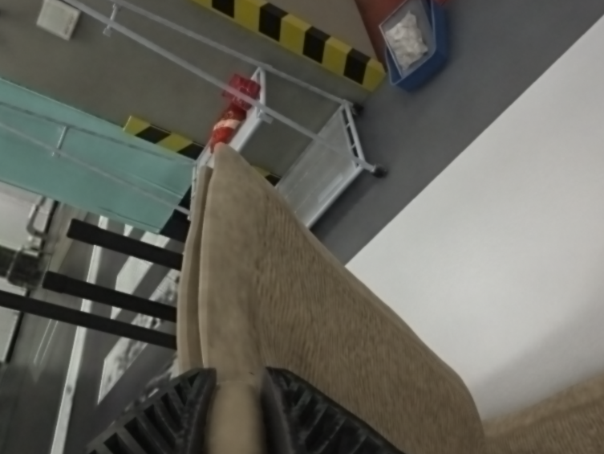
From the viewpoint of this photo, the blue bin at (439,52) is 5.9 feet away.
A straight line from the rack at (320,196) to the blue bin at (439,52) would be 2.1 feet long.
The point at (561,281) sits 1.1 feet from the camera.
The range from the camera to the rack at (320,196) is 6.8 feet.
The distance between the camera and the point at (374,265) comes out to 1.6 feet.
